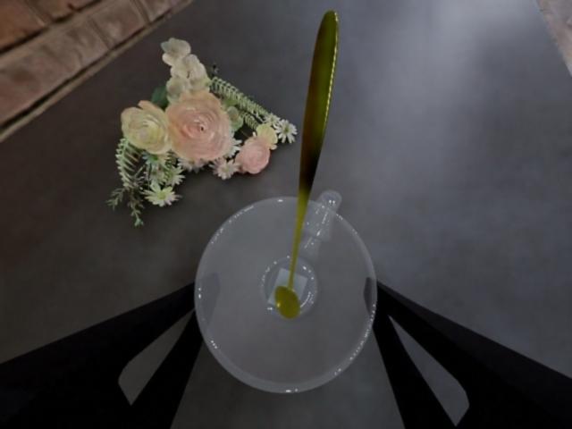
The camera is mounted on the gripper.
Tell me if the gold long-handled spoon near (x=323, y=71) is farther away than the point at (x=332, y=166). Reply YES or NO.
NO
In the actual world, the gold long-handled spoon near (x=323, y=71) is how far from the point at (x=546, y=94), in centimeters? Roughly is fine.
45 cm
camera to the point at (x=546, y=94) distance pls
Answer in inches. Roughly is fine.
10 in
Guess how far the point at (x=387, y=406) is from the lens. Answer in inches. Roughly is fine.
5 in
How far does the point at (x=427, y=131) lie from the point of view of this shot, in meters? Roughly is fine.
0.24 m
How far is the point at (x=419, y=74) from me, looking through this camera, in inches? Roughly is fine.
12 in
